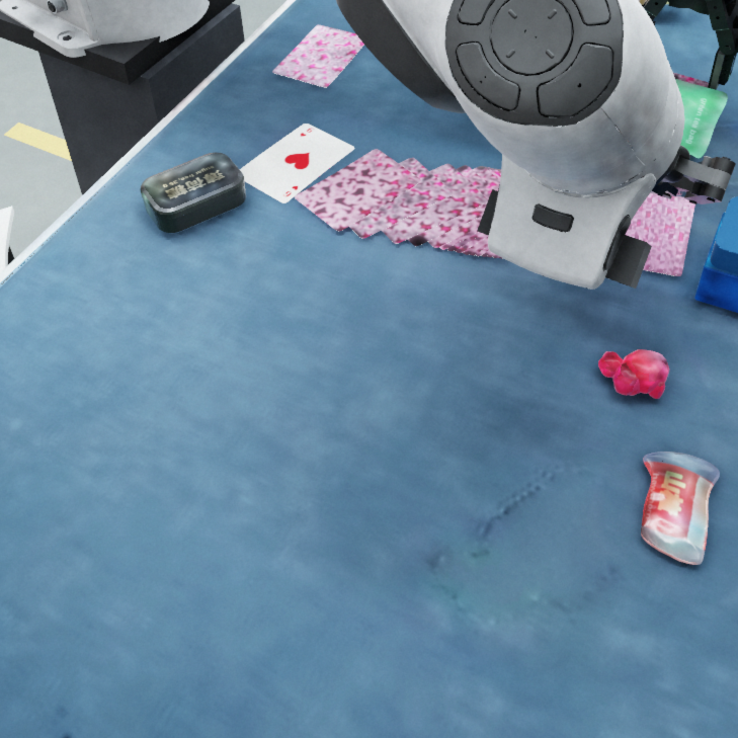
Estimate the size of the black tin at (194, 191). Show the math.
Actual size ≈ 7.8 cm
Endpoints: (146, 211), (242, 173)
Size in pixels = sqrt((242 - 146)^2 + (211 - 173)^2) = 103 px
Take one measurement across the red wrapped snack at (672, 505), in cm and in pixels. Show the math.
Actual size ≈ 3.5 cm
Endpoints: (645, 500), (707, 512)
Size in pixels = sqrt((707 - 645)^2 + (512 - 500)^2) = 63 px
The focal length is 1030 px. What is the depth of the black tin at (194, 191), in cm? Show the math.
Depth = focal length * actual size / size in pixels = 1030 * 7.8 / 103 = 78.0 cm
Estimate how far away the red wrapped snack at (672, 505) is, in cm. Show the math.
Depth = focal length * actual size / size in pixels = 1030 * 3.5 / 63 = 57.2 cm
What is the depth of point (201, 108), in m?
0.895
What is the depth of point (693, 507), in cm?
60.0
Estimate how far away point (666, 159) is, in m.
0.527
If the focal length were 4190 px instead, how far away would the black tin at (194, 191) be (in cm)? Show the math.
Depth = focal length * actual size / size in pixels = 4190 * 7.8 / 103 = 317.3 cm
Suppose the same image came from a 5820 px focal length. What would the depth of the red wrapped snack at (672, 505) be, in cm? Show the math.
Depth = focal length * actual size / size in pixels = 5820 * 3.5 / 63 = 323.3 cm
